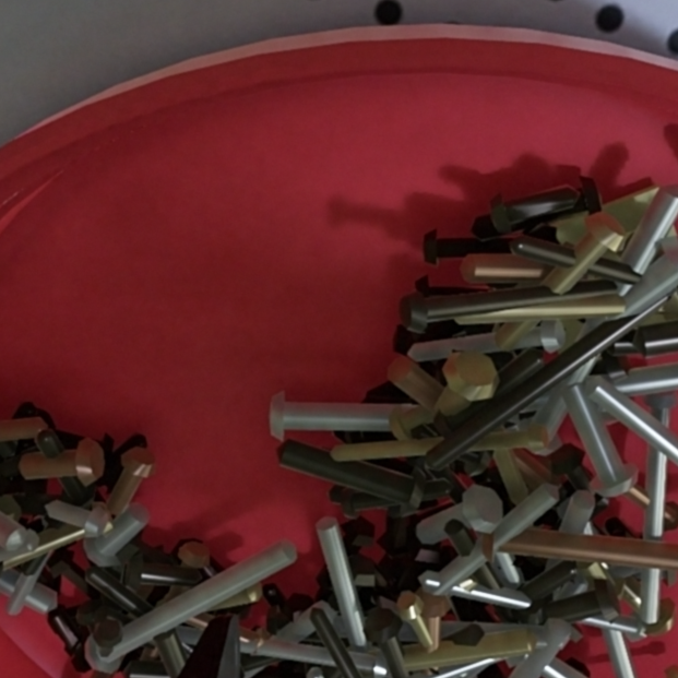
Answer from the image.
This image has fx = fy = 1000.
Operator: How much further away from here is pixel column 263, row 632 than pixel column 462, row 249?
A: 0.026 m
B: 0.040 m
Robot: A: 0.026 m
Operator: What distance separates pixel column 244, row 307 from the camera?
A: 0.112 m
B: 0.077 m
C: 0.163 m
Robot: A: 0.112 m
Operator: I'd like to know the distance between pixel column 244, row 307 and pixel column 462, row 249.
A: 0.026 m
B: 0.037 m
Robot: A: 0.026 m
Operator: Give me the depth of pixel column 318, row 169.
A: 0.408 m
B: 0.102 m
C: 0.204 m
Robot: B: 0.102 m
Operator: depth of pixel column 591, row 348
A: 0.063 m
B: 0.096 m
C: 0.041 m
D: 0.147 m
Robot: B: 0.096 m
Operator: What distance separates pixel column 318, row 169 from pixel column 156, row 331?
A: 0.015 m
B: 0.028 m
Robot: B: 0.028 m
